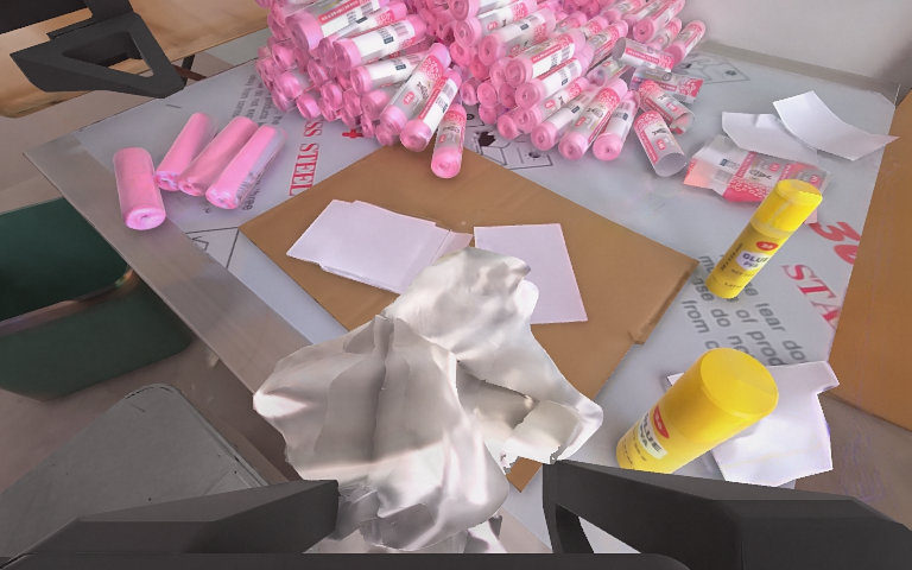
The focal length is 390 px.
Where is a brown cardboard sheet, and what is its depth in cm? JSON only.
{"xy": [626, 299], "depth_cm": 31.1}
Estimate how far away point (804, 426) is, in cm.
25.0
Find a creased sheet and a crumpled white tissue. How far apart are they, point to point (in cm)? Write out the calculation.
Creased sheet: pixel (754, 132), depth ≈ 44.4 cm
Crumpled white tissue: pixel (445, 368), depth ≈ 10.4 cm
Offset across the image ≈ 39.0 cm
Depth offset = 44.4 − 10.4 = 34.0 cm
Straight-line distance = √(offset across the image² + depth offset²) = √(39.0² + 34.0²) = 51.7 cm
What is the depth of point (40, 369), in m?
0.697
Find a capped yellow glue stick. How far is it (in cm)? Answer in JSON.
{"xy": [651, 442], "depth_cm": 19.9}
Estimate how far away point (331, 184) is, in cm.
41.1
